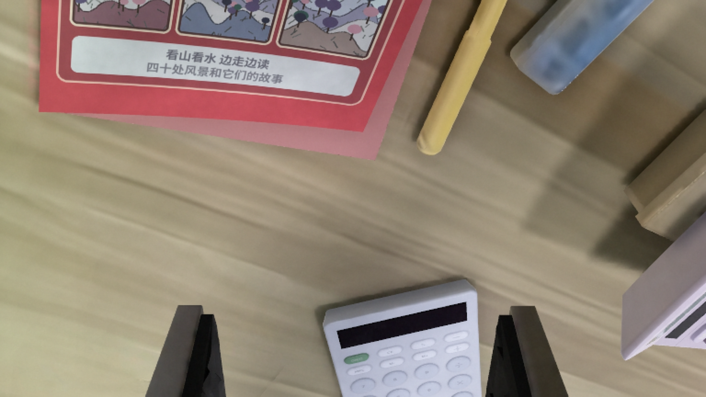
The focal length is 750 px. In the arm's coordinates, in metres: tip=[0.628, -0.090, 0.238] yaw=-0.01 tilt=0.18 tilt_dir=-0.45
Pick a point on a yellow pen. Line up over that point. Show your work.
Yellow pen: at (446, 107)
Going straight down, the gripper lands: above the image
Error right in the image ≈ 0.073 m
Error up in the image ≈ -0.078 m
Image right, in the arm's axes = (cos(yaw), sin(yaw)) = (cos(-0.01), sin(-0.01)) = (1.000, -0.010)
Image up, in the arm's axes = (-sin(yaw), cos(yaw)) = (0.010, 1.000)
Move = error right · image right + error up · image up = 0.073 · (1.000, -0.010) + (-0.078) · (0.010, 1.000) = (0.072, -0.079) m
New position = tip + move = (0.628, -0.090) + (0.072, -0.079) = (0.700, -0.169) m
Length of the move = √(0.072² + (-0.079)²) = 0.107 m
Already lined up (within 0.02 m)? 0.107 ≥ 0.02, so no
